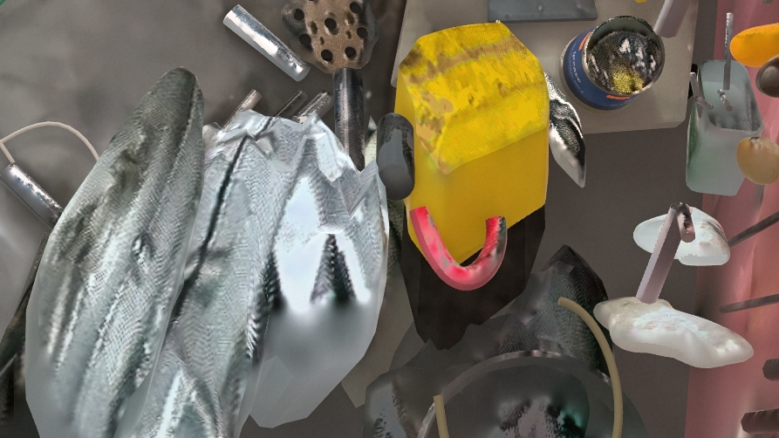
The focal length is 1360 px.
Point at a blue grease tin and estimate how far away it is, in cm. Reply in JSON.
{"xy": [599, 81], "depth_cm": 153.5}
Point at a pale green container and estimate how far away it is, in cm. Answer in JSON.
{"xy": [727, 123], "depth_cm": 158.0}
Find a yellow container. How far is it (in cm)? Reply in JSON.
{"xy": [475, 140], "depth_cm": 147.4}
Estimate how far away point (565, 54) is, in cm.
159.3
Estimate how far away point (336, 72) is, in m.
1.636
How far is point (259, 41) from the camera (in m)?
1.654
